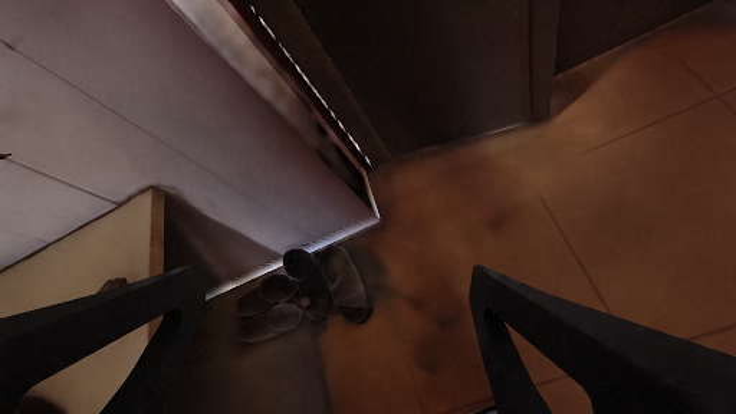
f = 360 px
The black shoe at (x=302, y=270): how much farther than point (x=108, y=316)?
100.6 centimeters
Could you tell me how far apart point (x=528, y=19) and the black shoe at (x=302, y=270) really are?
86.5 centimeters
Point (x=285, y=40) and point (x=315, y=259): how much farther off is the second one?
39.2 centimeters
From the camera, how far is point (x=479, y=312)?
11.0 centimeters
